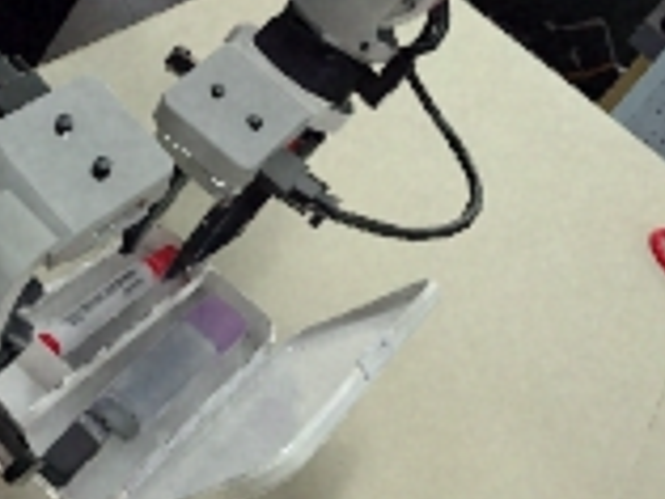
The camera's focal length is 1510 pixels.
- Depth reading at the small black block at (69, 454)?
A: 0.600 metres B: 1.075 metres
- A
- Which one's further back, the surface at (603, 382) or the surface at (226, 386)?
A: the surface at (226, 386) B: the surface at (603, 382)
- B
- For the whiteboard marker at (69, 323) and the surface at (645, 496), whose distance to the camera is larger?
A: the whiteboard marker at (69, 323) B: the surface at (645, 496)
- B
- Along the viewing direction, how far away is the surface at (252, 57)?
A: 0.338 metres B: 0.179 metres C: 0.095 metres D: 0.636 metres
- D
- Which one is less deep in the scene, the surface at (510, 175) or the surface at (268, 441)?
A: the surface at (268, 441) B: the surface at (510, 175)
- A
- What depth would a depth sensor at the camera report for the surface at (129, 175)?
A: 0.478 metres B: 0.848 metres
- A
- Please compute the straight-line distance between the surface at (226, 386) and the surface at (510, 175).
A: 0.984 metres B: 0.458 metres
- B
